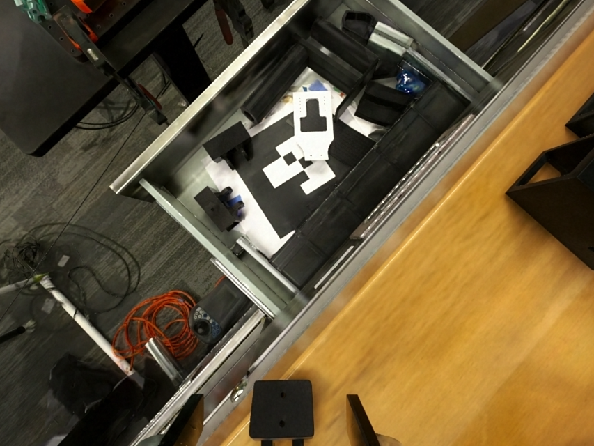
**Along the viewing direction, how far away is the drawer at (341, 255), in millimeters?**
283 mm

**Along the viewing direction, how far away is the black tube at (275, 86), in millimeters?**
394 mm

**Along the viewing direction, how far away is point (70, 291), in millimeters?**
1073 mm

**Along the viewing direction, how far away is point (306, 181), in millimeters?**
413 mm

**Along the viewing direction, how far away is point (42, 251), in millimeters?**
1059 mm

**Along the viewing direction, how far away is point (143, 208), in millimeters?**
1108 mm

